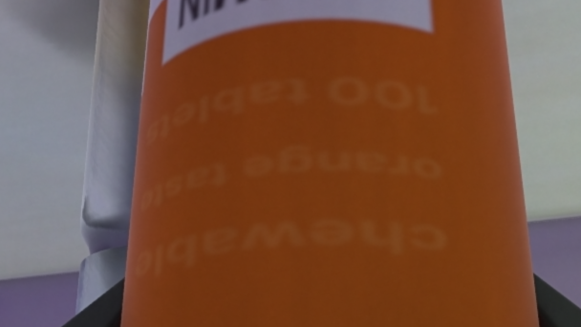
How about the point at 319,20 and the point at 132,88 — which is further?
the point at 132,88

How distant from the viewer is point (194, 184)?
0.09 metres

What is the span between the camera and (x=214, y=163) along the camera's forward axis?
0.09m

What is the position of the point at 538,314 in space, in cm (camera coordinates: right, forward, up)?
(3.1, 9.4, -1.9)

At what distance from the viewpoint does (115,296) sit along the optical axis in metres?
0.10

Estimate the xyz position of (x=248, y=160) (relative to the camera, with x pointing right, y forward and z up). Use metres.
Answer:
(-0.004, 0.083, 0.000)

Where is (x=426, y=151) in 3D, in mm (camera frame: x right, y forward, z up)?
(15, 84, 1)

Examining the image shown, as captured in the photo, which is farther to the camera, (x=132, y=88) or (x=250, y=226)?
(x=132, y=88)

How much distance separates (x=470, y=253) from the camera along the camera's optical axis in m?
0.08

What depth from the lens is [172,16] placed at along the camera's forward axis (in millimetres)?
100

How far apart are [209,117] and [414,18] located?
0.088 ft

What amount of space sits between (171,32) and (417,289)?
0.151 ft

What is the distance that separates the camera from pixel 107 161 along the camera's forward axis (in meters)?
0.20

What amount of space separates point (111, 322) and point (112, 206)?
0.334 ft

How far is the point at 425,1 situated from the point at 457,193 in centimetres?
2.4

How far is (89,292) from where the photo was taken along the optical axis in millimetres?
190

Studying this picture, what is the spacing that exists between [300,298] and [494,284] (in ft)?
0.07

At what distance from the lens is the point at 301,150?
0.08 metres

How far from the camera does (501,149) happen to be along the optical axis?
0.302 ft

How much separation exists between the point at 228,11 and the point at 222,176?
0.02 meters

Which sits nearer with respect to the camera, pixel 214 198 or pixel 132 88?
pixel 214 198
